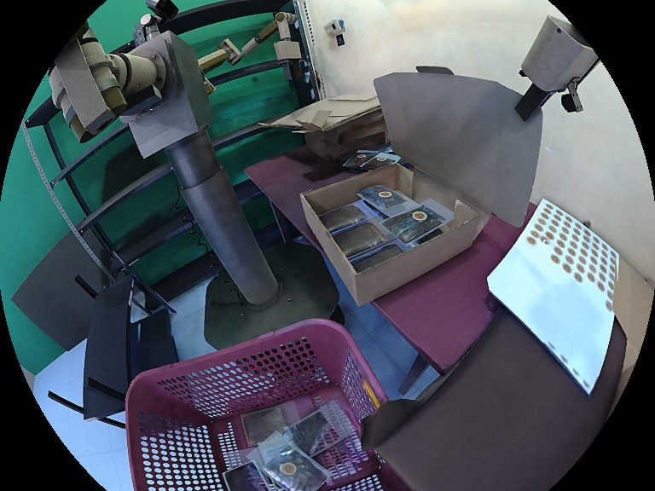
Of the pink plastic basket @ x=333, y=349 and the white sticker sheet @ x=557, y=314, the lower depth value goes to the white sticker sheet.
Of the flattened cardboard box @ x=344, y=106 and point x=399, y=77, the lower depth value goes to point x=399, y=77.
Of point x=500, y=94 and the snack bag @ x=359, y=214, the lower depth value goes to point x=500, y=94.
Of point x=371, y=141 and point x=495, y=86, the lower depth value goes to point x=495, y=86.
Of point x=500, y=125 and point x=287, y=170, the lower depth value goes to point x=500, y=125.
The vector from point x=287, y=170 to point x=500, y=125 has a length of 32.9 in.
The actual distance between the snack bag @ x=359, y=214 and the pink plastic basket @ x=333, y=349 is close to 13.3 in.
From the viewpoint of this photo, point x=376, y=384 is 12.2 in away.
